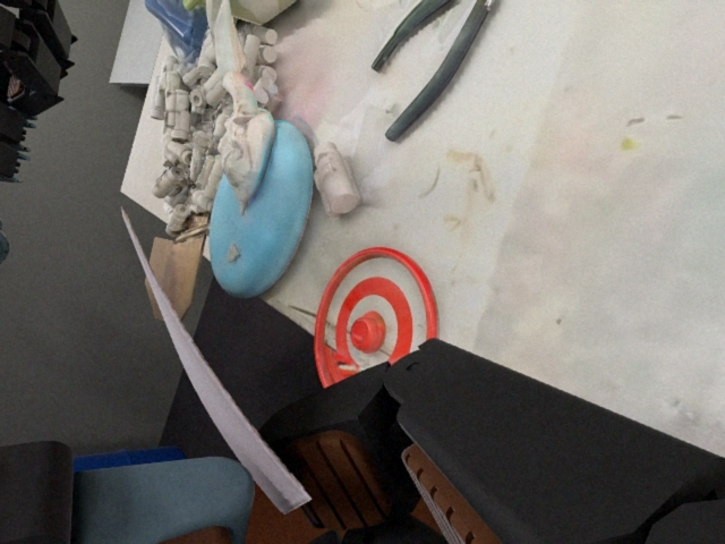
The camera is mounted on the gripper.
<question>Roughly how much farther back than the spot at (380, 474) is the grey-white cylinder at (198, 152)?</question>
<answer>Looks like 41.2cm.</answer>
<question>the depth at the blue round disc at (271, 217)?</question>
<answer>The camera is 35.6cm from the blue round disc at (271, 217).</answer>
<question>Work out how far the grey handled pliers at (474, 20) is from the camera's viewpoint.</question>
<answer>Its depth is about 24.0cm.</answer>
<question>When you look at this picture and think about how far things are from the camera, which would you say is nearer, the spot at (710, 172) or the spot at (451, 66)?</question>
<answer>The spot at (710, 172) sits closer.</answer>
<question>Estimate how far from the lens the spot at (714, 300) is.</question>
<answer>Roughly 14.4cm.</answer>
